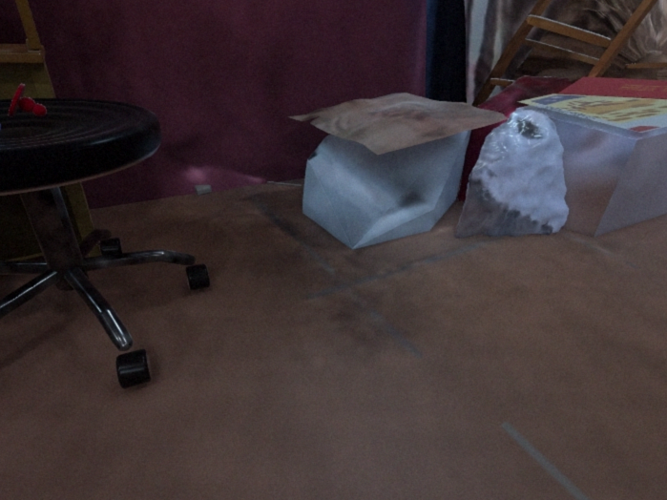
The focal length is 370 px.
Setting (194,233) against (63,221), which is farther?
(194,233)

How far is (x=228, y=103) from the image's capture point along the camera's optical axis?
0.996m

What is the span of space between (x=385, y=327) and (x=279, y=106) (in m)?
0.743

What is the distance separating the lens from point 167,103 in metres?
0.925

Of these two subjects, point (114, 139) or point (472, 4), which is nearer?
point (114, 139)

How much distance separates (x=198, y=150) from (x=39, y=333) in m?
0.603

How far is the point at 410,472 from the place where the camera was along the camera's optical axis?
423 mm

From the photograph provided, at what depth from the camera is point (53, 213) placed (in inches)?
19.54

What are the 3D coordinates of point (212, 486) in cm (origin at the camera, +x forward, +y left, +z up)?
(39.9, 12.9, -25.0)

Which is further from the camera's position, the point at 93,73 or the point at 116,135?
the point at 93,73

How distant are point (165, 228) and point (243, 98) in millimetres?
414

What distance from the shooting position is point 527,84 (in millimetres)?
1070

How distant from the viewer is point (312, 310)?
2.140ft

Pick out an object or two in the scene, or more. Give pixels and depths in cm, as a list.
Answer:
- black round stool (56,137): 41.6 cm
- red knobbed disc (26,106): 44.7 cm
- brown cloth (421,117): 80.9 cm
- white plastic bag (531,194): 88.3 cm

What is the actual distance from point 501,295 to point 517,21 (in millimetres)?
1057

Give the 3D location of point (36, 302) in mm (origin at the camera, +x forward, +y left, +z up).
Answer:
(634, 508, -89)

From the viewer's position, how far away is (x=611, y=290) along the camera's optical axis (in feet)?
2.468

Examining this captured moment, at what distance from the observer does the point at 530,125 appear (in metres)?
0.852
